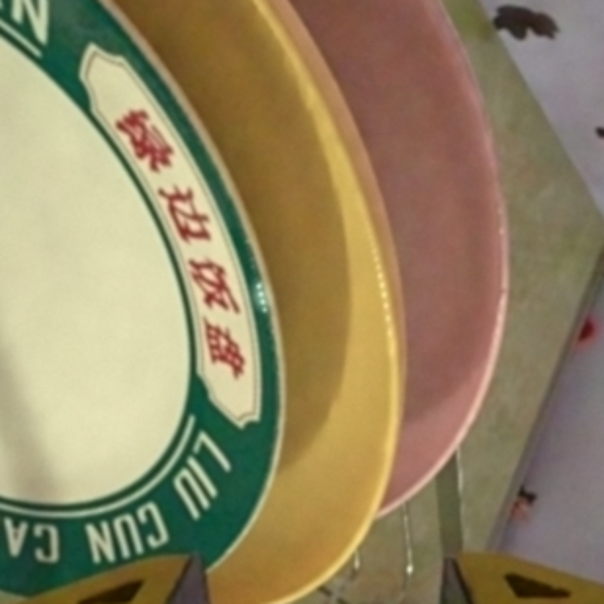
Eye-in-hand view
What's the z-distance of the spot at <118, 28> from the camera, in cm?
13.3 centimeters

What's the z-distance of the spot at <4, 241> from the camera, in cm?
18.1 centimeters

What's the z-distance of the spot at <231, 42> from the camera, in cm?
15.6 centimeters

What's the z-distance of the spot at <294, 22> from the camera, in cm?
12.6 centimeters

